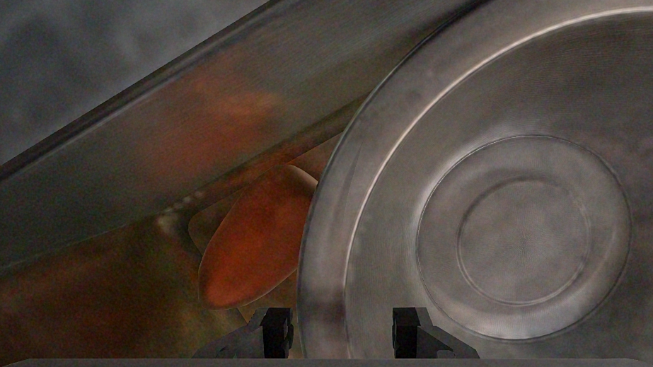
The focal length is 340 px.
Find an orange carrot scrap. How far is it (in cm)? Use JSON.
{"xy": [239, 250], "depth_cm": 20.7}
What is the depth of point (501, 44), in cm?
14.0
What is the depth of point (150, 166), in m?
0.119
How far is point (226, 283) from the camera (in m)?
0.214
